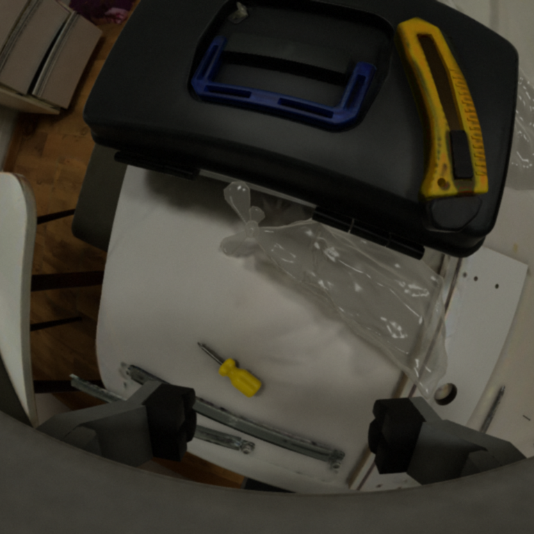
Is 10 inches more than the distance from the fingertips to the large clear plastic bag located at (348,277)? yes
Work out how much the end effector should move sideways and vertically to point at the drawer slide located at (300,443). right by 0.7 inches, down by 7.3 inches
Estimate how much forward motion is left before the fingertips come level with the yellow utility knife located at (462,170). 2.4 inches
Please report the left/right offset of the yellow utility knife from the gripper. right by 3.8 inches
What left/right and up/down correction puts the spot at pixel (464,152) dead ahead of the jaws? right by 3.9 inches, up by 4.2 inches
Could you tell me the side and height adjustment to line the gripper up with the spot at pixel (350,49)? right by 1.9 inches, up by 7.8 inches
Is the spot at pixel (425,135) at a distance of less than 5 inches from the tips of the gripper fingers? no
